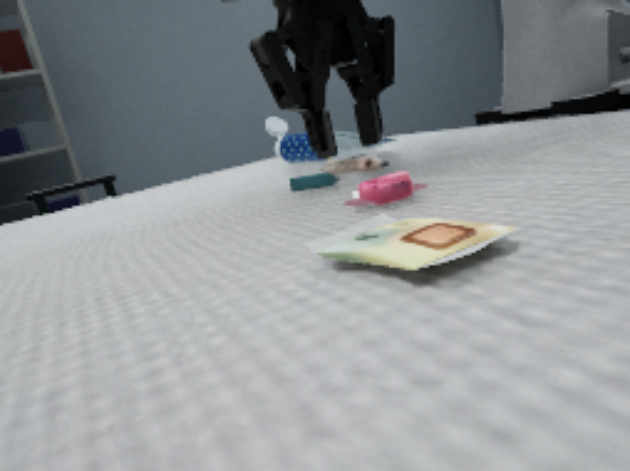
Q: Can you measure pixel (338, 335) to the yellow snack packet at (383, 249)? No need to be exact. Tell me briefly.
A: Around 5 centimeters.
Q: Is it the case that the yellow snack packet at (383, 249) is closer to the camera than pixel (388, 358)? Answer yes or no.
A: no
Q: Which is nearest the camera out of pixel (316, 420) and pixel (338, 335)? Answer in a sentence.
A: That's pixel (316, 420).
